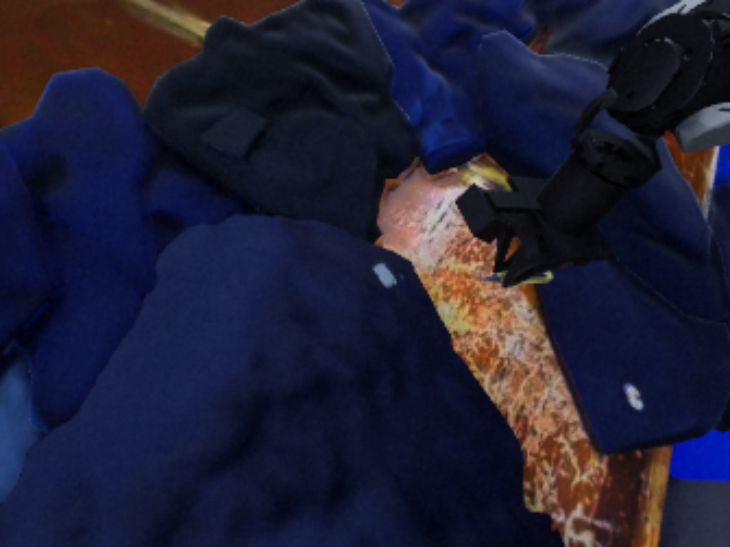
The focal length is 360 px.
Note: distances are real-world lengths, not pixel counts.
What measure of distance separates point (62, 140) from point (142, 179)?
98mm

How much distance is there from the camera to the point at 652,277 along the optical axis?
51.4cm

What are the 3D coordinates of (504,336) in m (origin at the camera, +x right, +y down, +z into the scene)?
(0.184, 0.085, 0.456)

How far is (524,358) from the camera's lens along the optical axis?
1.444 feet

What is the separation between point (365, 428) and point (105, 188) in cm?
38.3

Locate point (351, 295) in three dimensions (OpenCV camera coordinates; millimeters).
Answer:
(-13, 26, 391)

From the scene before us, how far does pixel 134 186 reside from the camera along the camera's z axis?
42.6 cm

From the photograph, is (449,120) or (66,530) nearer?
(66,530)

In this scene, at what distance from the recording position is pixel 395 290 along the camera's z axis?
1.364 ft

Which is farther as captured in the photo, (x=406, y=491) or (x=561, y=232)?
(x=561, y=232)

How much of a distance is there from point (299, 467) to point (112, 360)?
20.5 cm

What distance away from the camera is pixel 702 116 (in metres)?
0.218

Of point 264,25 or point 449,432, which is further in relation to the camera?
point 264,25

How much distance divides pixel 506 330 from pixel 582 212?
21.2cm

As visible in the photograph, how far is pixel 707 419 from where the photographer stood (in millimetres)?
404

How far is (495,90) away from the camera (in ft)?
2.084

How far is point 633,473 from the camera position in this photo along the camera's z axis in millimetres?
371
